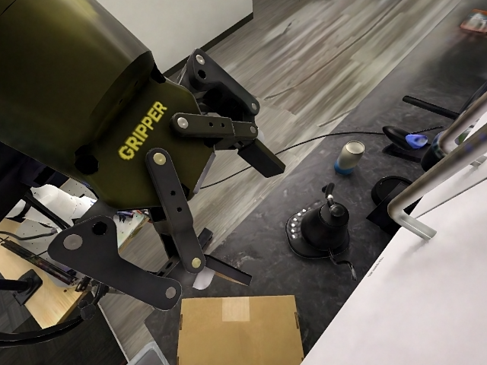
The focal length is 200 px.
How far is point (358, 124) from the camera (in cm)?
85.8
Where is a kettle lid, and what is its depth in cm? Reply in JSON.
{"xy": [328, 217], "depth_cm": 52.2}
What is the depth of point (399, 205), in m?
0.140
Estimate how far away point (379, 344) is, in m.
0.105
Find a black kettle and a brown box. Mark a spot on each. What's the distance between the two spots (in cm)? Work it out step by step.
Black kettle: pixel (313, 233), depth ≈ 57.7 cm
Brown box: pixel (224, 331), depth ≈ 52.3 cm
Offset across the image ≈ 35.9 cm
Depth offset = 57.7 - 52.3 = 5.4 cm
Total distance = √(offset across the image² + depth offset²) = √(35.9² + 5.4²) = 36.3 cm
